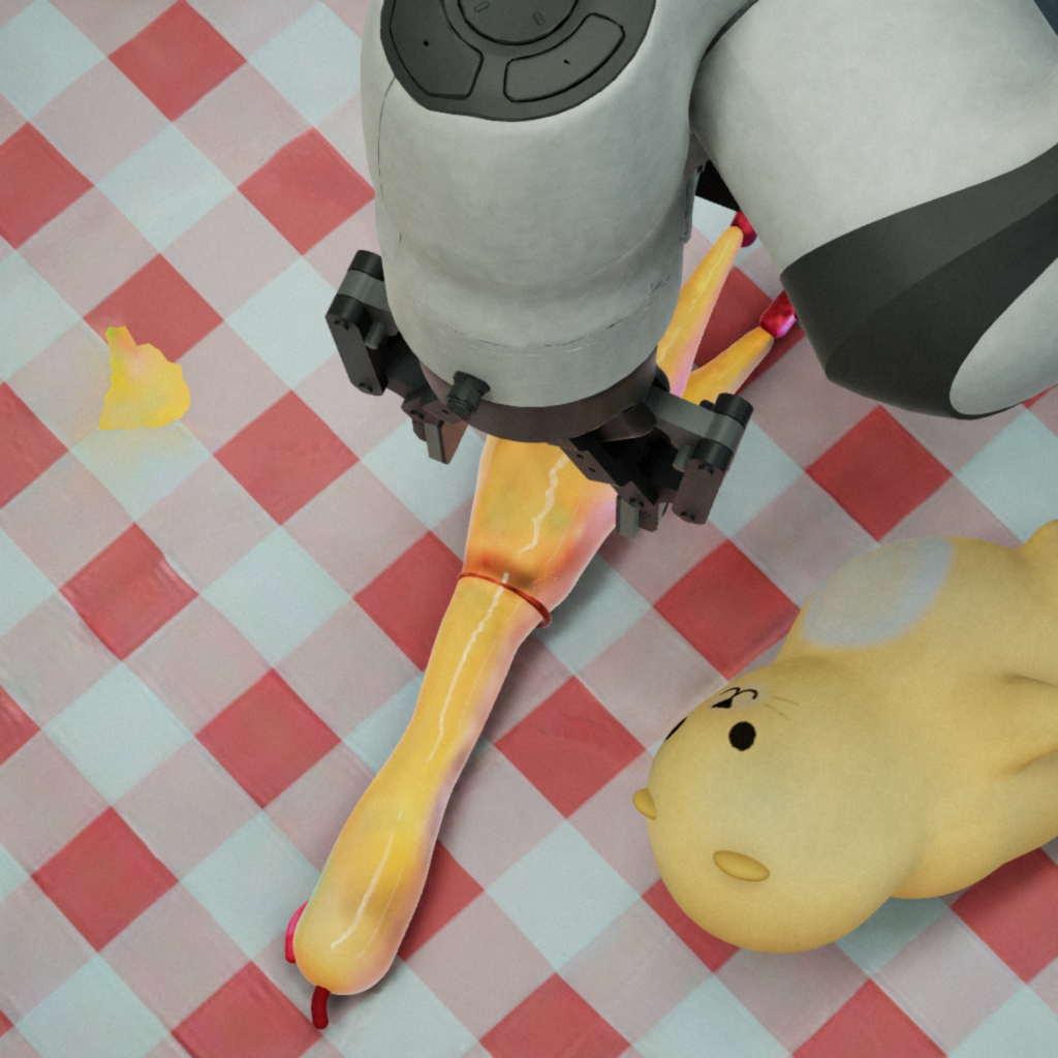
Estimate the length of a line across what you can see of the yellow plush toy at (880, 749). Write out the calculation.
True size ≈ 11.7 cm
Edge pixels: (815, 590), (940, 895)
Apparent size = sqrt((940 - 815)^2 + (895 - 590)^2) = 330 px
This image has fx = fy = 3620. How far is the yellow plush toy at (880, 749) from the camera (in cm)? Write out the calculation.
Distance = focal length * true size / apparent size = 3620 * 11.7 / 330 = 128.3 cm
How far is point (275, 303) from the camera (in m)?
1.416
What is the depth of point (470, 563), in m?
1.333
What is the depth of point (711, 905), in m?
1.215
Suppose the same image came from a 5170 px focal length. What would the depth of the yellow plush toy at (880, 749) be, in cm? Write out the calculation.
Distance = focal length * true size / apparent size = 5170 * 11.7 / 330 = 183.3 cm
